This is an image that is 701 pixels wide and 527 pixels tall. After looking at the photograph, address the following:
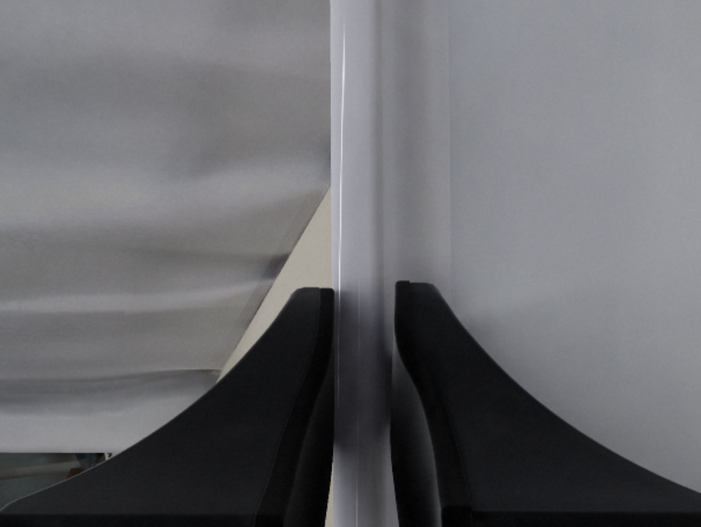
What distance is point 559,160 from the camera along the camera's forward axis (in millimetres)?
142

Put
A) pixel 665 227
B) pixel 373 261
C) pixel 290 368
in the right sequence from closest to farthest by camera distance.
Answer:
pixel 290 368 < pixel 373 261 < pixel 665 227

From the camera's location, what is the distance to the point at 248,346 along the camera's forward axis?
2.311ft

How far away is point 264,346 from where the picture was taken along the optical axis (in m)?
0.097

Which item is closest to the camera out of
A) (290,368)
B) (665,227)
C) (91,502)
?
(91,502)

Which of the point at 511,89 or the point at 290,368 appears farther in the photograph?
the point at 511,89

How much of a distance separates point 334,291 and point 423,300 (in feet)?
0.064

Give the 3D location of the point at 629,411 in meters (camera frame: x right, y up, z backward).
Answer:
(0.050, -0.027, -0.141)

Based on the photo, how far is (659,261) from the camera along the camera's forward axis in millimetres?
144

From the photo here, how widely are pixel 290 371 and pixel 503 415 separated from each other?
2.5 centimetres

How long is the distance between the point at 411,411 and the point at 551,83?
78mm

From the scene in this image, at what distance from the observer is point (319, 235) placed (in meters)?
0.577

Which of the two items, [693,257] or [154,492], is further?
[693,257]

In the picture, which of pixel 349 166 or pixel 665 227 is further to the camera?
pixel 665 227

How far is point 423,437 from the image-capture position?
0.081 m

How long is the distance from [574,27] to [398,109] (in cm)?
3.8

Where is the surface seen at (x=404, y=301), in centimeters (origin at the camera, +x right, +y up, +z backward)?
(0.7, -0.5, -10.9)

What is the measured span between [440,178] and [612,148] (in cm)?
3.3

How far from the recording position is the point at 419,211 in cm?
13.6

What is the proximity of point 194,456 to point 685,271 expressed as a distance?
107 millimetres

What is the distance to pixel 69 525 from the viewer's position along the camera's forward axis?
5.7cm

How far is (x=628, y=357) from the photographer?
0.466 ft

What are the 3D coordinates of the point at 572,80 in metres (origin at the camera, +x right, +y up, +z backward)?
(0.040, 0.033, -0.143)
